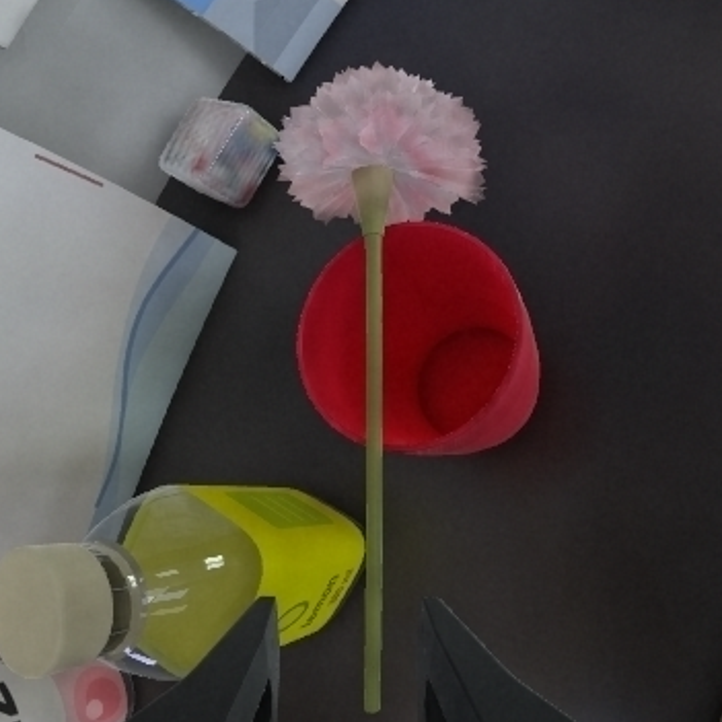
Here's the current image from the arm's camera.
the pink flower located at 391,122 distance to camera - 18.4 centimeters
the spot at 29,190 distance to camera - 23.5 centimeters
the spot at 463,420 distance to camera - 26.6 centimeters
